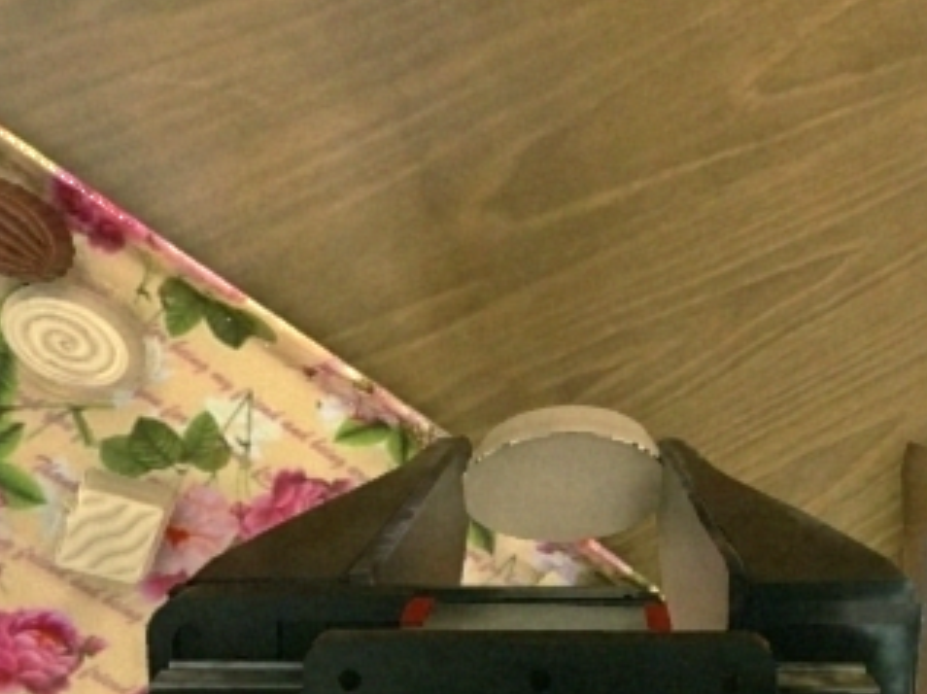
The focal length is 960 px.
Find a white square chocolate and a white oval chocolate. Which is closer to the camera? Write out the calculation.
White square chocolate: pixel (118, 543), depth ≈ 28.1 cm
White oval chocolate: pixel (564, 470), depth ≈ 18.4 cm
Depths: 18.4 < 28.1
Answer: white oval chocolate
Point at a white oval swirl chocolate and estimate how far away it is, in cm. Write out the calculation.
Pixel: (74, 357)
Opposite edges: (52, 379), (94, 294)
Apparent span = √((94 - 52)² + (379 - 294)²) = 95 px
Actual span ≈ 2.7 cm
Depth = focal length × actual span / apparent span = 960 × 2.7 / 95 = 27.3 cm
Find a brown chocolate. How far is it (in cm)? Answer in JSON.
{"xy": [1, 214], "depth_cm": 26.1}
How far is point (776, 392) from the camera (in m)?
0.370
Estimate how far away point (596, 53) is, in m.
0.330
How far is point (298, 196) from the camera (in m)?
0.305
